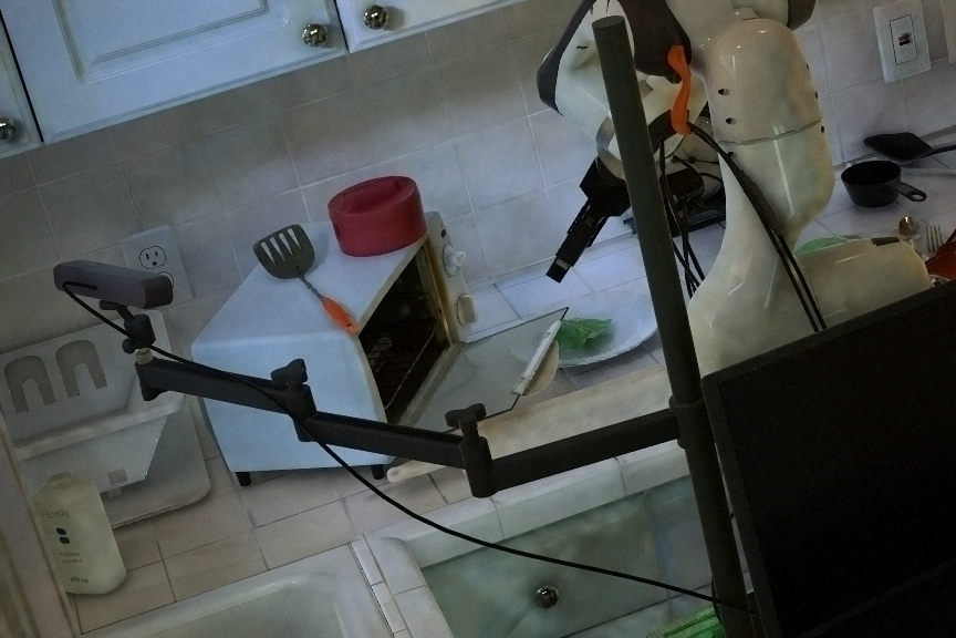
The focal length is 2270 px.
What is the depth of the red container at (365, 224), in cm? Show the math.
True size: about 11.8 cm
Edge pixels: (334, 229), (422, 204)
Size in the image = sqrt((422 - 334)^2 + (229 - 204)^2) = 91 px
Depth = focal length * true size / size in the image = 2270 * 11.8 / 91 = 294.4 cm
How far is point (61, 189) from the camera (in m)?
3.034
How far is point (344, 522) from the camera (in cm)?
271.3
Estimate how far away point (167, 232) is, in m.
3.091
